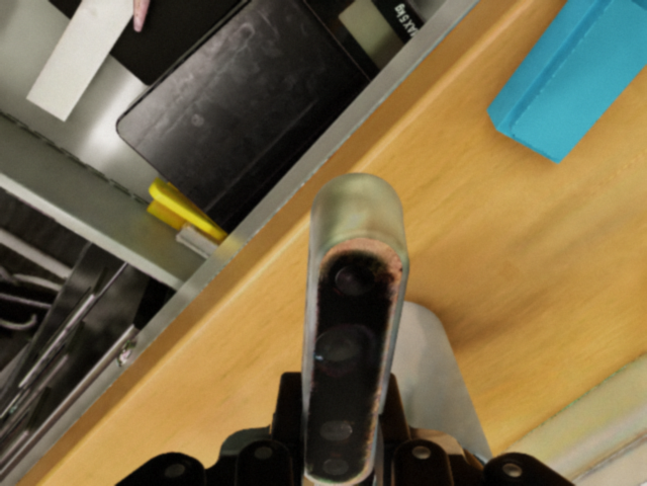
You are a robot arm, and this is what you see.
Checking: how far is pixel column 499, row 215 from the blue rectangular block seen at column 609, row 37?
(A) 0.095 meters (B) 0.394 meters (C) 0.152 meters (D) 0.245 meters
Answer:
(A) 0.095 meters
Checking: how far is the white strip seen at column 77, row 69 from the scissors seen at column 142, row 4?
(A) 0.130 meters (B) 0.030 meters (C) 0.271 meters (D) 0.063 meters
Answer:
(D) 0.063 meters
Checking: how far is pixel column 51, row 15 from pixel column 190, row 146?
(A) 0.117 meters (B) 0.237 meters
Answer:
(A) 0.117 meters
